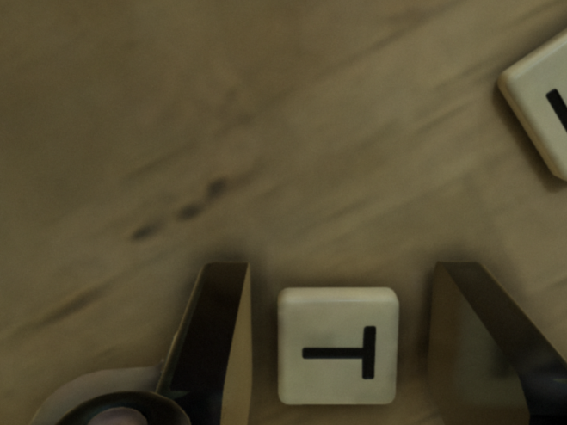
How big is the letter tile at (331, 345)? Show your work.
Physical size ≈ 1.9 cm
Edge pixels: (278, 345), (397, 345)
Size in pixels = 397 - 278 = 119 px
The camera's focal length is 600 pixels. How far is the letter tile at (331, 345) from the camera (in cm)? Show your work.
Distance from the camera = focal length * physical size / size in pixels = 600 * 1.9 / 119 = 9.6 cm
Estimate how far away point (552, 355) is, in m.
0.063
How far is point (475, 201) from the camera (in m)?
0.094
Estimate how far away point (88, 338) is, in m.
0.099
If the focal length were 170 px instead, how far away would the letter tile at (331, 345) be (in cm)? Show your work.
Distance from the camera = focal length * physical size / size in pixels = 170 * 1.9 / 119 = 2.7 cm
